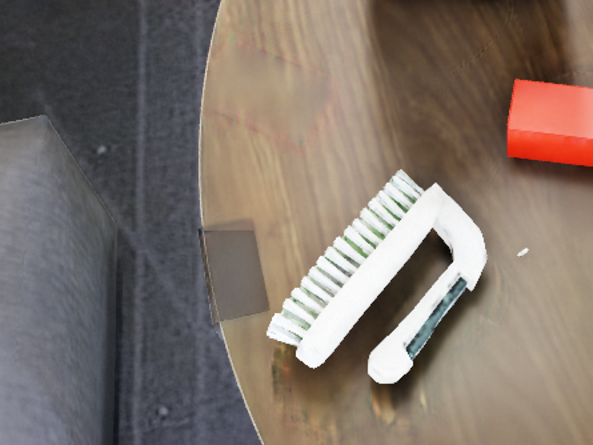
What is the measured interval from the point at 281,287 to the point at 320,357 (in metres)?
0.059

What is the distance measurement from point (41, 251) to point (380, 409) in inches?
38.32

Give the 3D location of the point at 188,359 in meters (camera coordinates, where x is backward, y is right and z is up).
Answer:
(-1.847, -0.137, -0.175)

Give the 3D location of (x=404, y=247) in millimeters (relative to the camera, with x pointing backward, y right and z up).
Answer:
(-655, 50, -11)

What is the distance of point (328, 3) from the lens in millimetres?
756

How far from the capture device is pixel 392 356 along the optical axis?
648 mm

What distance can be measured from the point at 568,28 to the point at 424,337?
191 millimetres

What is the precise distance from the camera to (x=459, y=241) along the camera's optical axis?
2.189 ft

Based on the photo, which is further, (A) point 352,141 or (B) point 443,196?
(A) point 352,141

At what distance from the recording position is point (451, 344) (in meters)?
0.668

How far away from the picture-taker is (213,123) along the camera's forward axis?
0.735 metres

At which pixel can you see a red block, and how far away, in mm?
[561, 112], 679 mm

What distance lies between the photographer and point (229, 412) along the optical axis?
71.21 inches

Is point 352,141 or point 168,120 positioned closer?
point 352,141

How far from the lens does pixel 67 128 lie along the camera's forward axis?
2018mm

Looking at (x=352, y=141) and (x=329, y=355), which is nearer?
(x=329, y=355)

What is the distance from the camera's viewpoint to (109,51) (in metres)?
2.063

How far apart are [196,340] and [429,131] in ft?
3.850
